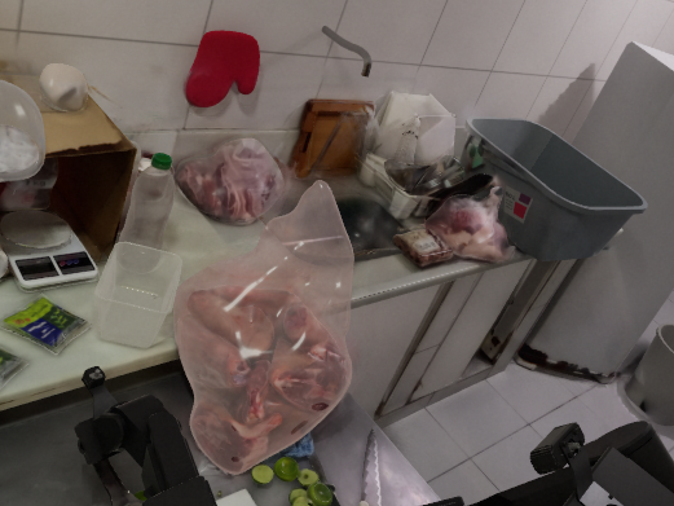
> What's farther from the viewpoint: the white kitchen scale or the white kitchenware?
the white kitchenware
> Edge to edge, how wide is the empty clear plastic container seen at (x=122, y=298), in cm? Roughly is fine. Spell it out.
fourteen centimetres
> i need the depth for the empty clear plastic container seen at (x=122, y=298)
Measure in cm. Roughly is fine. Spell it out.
one hundred forty-three centimetres
